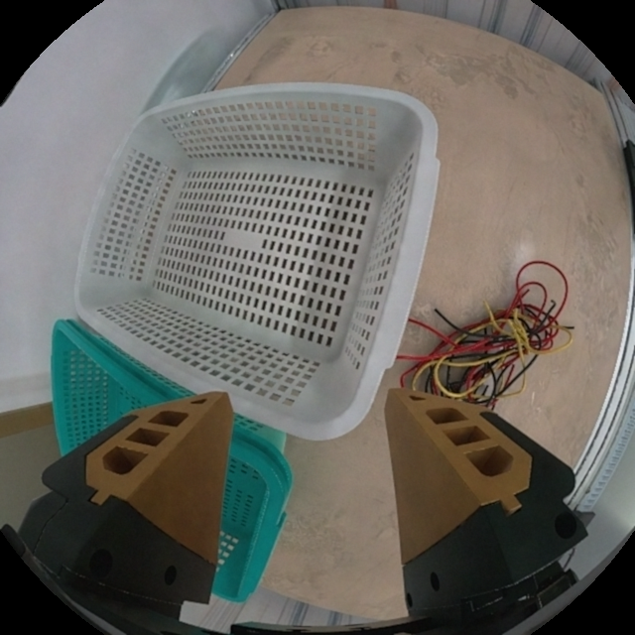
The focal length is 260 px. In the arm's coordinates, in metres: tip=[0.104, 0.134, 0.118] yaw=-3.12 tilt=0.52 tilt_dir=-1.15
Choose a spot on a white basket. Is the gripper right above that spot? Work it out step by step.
White basket: at (404, 142)
Spot straight below the gripper: (345, 355)
Gap right in the image ≈ 0.059 m
Gap up in the image ≈ 0.175 m
Image right, in the arm's axes = (cos(yaw), sin(yaw)) = (cos(-3.12), sin(-3.12)) = (-1.000, -0.022)
Image up, in the arm's axes = (-sin(yaw), cos(yaw)) = (0.022, -1.000)
Move = gap right · image right + gap up · image up = 0.059 · (-1.000, -0.022) + 0.175 · (0.022, -1.000) = (-0.055, -0.176) m
Target = tip + move = (0.104, 0.134) + (-0.055, -0.176) = (0.049, -0.042) m
Distance to move = √((-0.055)² + (-0.176)²) = 0.184 m
Lined up (within 0.02 m)? 0.184 ≥ 0.02, so no
